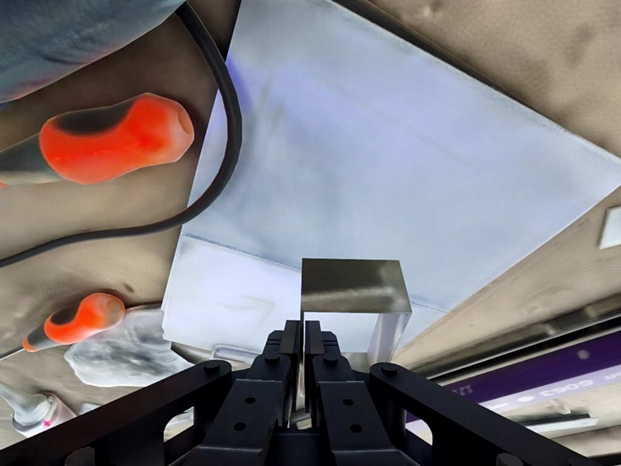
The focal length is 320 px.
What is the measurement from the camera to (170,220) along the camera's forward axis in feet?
0.572

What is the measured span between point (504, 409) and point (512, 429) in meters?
0.380

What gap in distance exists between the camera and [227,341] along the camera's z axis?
301mm

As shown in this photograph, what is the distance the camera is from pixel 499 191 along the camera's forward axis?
0.181m

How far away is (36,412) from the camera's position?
392 mm

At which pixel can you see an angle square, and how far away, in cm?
(575,422), 46.0 cm

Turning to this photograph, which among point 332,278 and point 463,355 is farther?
point 463,355

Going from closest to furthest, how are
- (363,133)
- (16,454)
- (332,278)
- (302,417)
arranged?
1. (16,454)
2. (332,278)
3. (363,133)
4. (302,417)

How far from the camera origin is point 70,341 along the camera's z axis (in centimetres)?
27.0

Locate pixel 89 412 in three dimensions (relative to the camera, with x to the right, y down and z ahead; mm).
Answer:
(-53, 43, 77)

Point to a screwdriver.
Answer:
(90, 310)

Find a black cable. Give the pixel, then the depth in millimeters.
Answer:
(228, 165), 145 millimeters

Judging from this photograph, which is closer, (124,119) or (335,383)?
(335,383)

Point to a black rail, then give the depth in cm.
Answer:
[527, 340], 29.9 cm

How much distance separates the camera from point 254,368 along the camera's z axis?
3.94 inches

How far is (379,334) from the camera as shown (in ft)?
0.522

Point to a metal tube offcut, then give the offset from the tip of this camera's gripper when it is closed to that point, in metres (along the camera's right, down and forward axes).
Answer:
[334,293], offset (0.013, -0.029, -0.024)

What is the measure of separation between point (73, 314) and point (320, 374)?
247 millimetres

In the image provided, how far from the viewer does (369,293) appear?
4.71 inches

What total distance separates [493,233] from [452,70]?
0.363 ft

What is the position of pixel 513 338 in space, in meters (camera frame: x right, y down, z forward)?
(0.196, 0.102, 0.307)

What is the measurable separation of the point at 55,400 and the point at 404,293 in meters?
0.512
